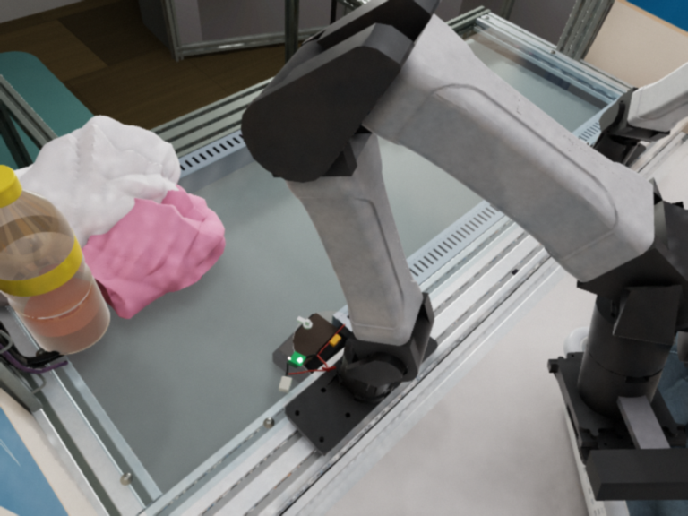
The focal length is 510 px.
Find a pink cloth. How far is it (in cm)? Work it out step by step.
Location: (162, 258)
Opposite edges: (133, 206), (178, 290)
Size in pixels = sqrt((178 - 133)**2 + (290 - 206)**2) = 95 px
Physical size ~ 12.1 cm
Distance = focal length * physical size / size in pixels = 510 * 12.1 / 95 = 65.0 cm
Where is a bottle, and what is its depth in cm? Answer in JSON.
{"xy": [39, 299], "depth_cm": 51.1}
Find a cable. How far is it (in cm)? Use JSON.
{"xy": [29, 369], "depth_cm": 53.6}
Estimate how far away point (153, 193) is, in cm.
68.5
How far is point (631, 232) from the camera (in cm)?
29.9
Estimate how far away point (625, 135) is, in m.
0.817
